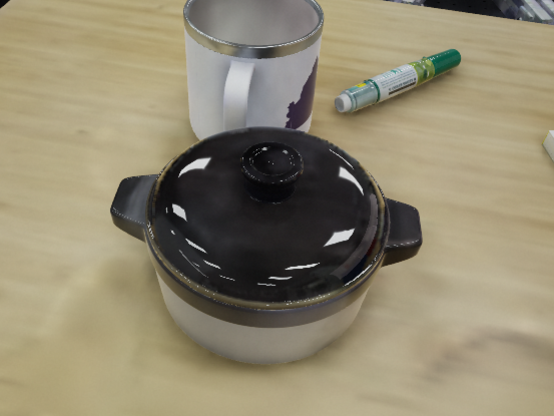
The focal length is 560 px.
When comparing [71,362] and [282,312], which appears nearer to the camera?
[282,312]

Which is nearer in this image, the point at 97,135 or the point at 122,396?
the point at 122,396

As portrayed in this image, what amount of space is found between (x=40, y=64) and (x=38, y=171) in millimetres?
137

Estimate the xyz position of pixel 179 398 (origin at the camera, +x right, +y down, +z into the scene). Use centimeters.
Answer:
(-4.8, 9.4, 27.5)

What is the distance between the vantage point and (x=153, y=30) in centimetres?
52.1

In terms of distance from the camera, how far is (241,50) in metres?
0.329

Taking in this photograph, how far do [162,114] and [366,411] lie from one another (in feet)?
0.880

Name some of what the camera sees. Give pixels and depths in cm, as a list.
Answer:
- white drink container [274, 79]: 34.6 cm
- green marker [396, 81]: 45.3 cm
- grey pot [288, 335]: 26.5 cm
- black pot lid [227, 203]: 26.7 cm

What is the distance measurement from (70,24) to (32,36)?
3.7 centimetres

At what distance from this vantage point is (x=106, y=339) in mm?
295

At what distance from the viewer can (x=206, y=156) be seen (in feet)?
0.955

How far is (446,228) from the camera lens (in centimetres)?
36.7

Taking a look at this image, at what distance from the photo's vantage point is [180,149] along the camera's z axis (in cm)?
40.6

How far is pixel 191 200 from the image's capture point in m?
0.268

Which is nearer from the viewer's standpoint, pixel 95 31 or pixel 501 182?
pixel 501 182

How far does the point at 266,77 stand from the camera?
34.3 centimetres

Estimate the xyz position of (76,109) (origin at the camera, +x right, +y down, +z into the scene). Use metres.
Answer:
(-0.154, -0.076, 0.431)

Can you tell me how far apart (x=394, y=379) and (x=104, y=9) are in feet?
1.450
